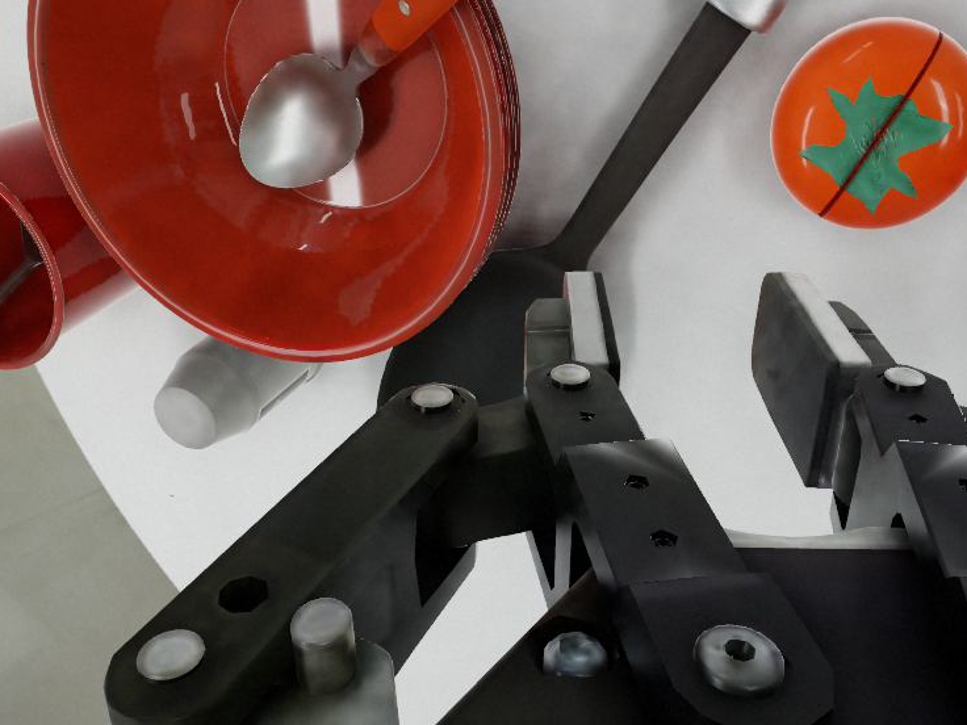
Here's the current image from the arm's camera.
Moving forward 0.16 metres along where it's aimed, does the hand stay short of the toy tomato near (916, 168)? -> No
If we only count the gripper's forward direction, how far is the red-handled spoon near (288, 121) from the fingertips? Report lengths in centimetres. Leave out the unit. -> 18.2
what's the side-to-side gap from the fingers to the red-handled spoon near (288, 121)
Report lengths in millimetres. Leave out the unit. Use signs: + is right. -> -111
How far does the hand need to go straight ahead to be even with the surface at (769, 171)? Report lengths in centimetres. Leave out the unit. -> 15.0
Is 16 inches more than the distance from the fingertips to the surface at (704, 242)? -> Yes
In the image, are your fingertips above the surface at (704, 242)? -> No
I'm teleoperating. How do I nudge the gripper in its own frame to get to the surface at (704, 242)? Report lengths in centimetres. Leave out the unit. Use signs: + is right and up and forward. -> (+3.8, -4.5, +15.6)
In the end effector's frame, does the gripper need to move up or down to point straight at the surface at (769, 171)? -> down
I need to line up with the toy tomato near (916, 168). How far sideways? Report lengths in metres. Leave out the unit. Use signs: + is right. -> +0.082
